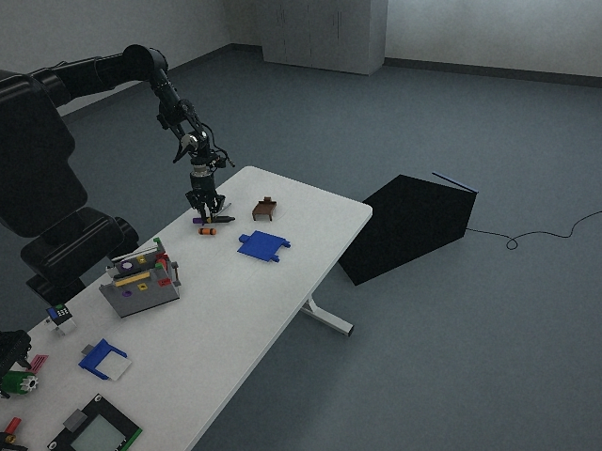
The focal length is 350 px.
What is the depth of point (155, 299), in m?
0.956
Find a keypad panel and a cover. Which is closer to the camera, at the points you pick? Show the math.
Keypad panel: at (58, 318), depth ≈ 89.8 cm
Cover: at (255, 248), depth ≈ 110.3 cm
Compare the depths: 89.8 < 110.3
Answer: keypad panel
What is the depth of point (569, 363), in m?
1.491
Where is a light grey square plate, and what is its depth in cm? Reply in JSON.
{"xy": [119, 363], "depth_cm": 85.1}
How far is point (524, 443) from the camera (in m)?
1.289
